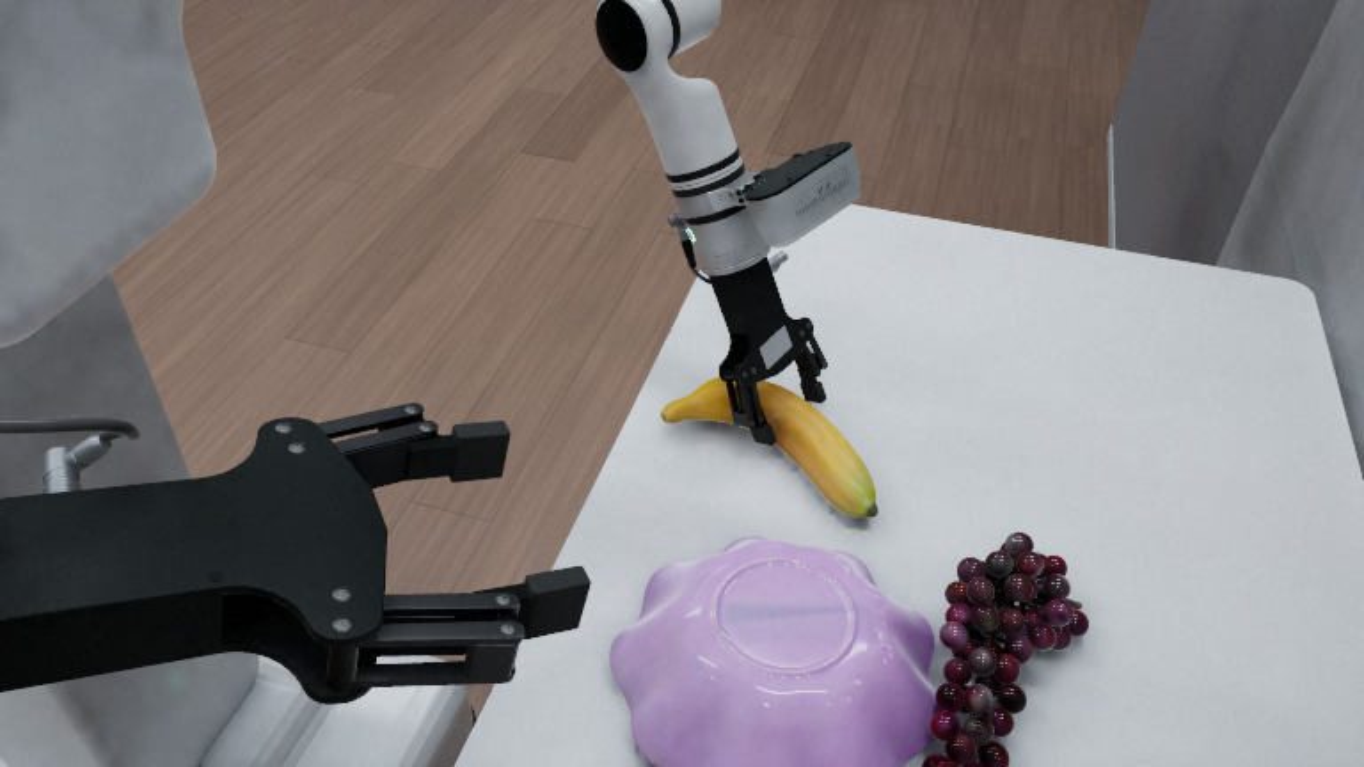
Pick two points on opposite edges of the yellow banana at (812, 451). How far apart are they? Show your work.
Actual size ≈ 4.4 cm
Opposite edges: (797, 466), (836, 429)
Size in the image = √((836 − 797)² + (466 − 429)²) = 54 px
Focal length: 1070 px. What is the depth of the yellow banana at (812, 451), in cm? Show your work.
Depth = focal length × actual size / size in the image = 1070 × 4.4 / 54 = 87.2 cm
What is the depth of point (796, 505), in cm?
84.5
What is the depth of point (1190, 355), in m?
1.000
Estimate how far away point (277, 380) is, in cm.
206.3
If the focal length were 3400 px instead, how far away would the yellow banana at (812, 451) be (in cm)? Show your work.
Depth = focal length × actual size / size in the image = 3400 × 4.4 / 54 = 277.0 cm
